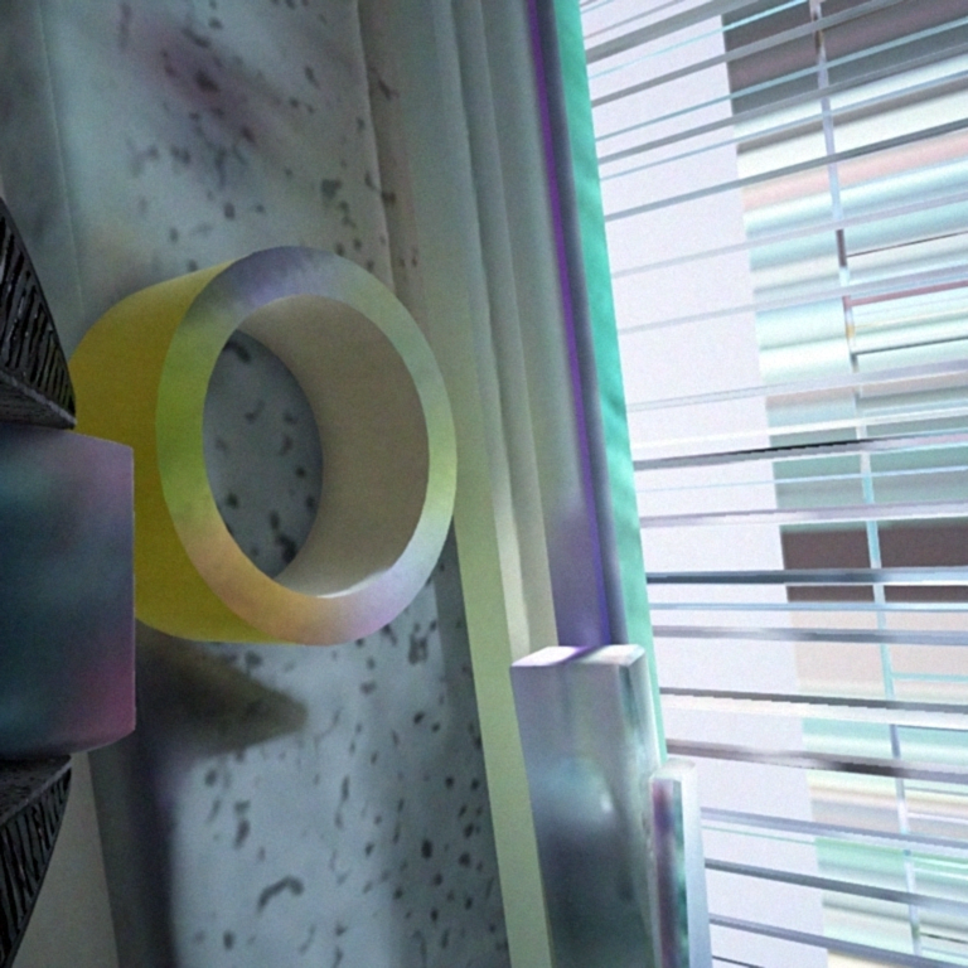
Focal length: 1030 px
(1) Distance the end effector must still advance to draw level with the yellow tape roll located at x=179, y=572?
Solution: around 1.5 inches
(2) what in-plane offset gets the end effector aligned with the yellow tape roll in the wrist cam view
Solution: right: 0.3 inches, up: 0.1 inches
